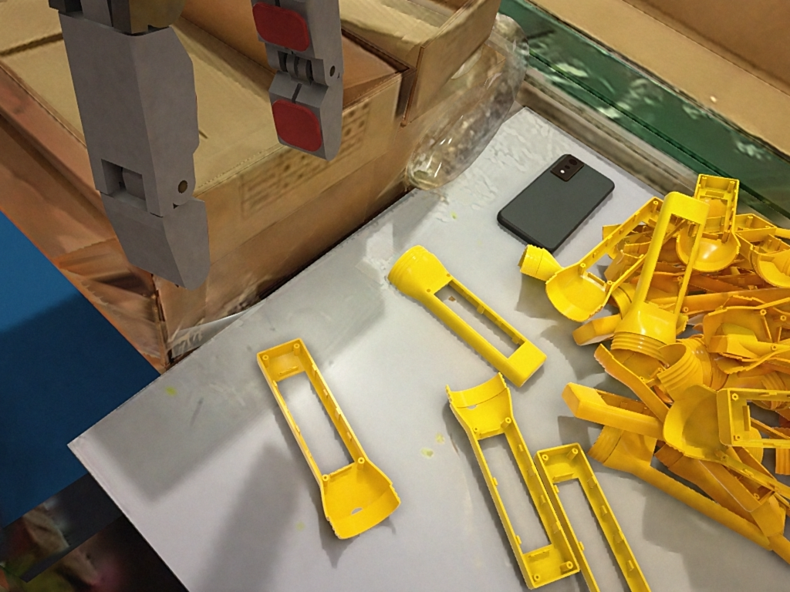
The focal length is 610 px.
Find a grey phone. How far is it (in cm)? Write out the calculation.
Position in the image: (561, 213)
Opposite edges: (533, 180), (580, 225)
Apparent size = sqrt((580 - 533)**2 + (225 - 180)**2) = 65 px
Real size ~ 7.7 cm
Distance from the camera = focal length * real size / apparent size = 610 * 7.7 / 65 = 72.3 cm
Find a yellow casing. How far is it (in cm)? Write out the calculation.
Position in the image: (540, 568)
Opposite edges: (475, 386), (552, 581)
Apparent size = sqrt((552 - 475)**2 + (581 - 386)**2) = 210 px
Real size ~ 16.1 cm
Distance from the camera = focal length * real size / apparent size = 610 * 16.1 / 210 = 46.8 cm
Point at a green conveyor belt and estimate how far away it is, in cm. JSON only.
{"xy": [696, 129], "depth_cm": 73.8}
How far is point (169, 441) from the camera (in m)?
0.46
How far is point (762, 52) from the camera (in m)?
0.82
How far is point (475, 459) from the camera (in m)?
0.50
